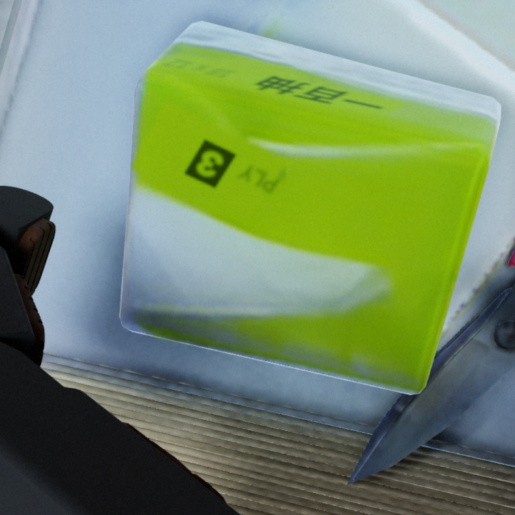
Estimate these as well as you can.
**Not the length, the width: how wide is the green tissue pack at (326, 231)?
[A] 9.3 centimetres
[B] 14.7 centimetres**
[A]

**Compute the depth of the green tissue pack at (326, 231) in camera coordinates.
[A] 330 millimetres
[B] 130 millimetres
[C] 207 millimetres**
[C]

